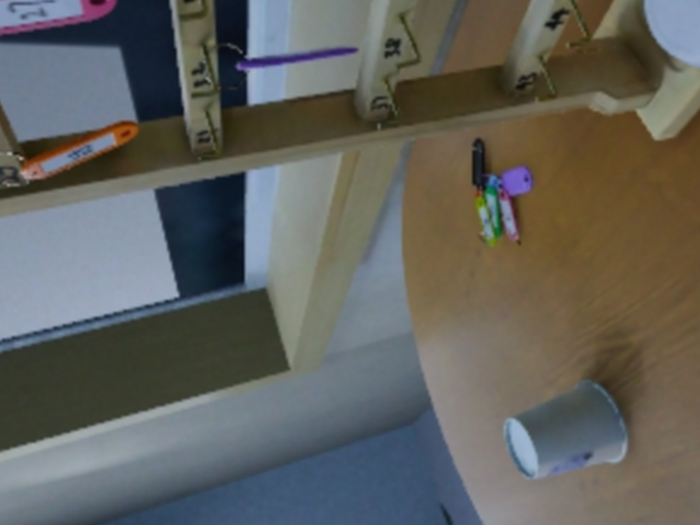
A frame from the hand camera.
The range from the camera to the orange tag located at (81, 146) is twenty-eight centimetres.
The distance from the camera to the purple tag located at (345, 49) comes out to twenty-seven centimetres.
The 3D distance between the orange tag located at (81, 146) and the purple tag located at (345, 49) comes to eleven centimetres.
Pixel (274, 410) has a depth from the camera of two hundred two centimetres.
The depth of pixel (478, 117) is thirty-seven centimetres.
